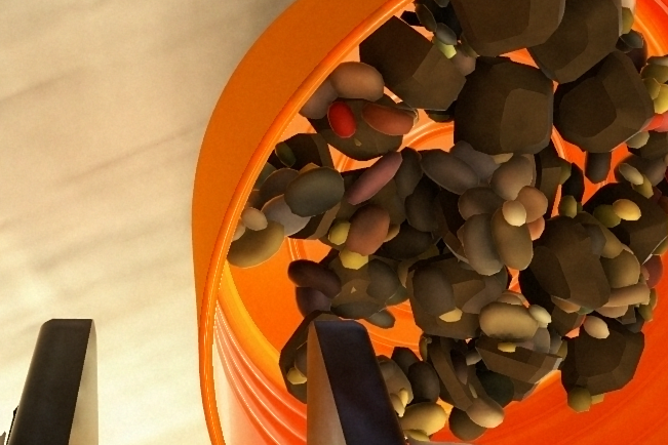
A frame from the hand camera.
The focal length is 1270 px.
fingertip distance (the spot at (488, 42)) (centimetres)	7
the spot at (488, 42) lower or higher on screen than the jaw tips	higher
